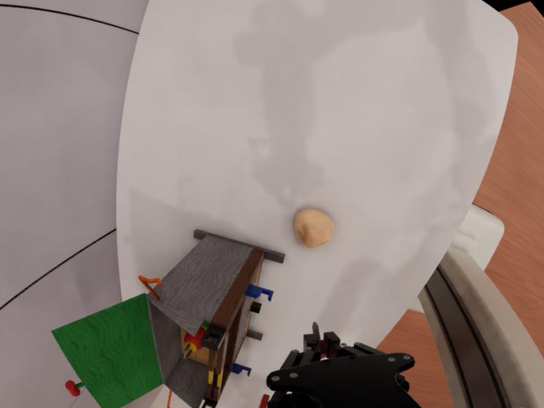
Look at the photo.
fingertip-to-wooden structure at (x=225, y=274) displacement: left 0.089 meters, up 0.036 meters, forward 0.140 meters
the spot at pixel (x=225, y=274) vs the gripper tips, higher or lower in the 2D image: higher
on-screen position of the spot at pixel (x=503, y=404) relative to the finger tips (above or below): below
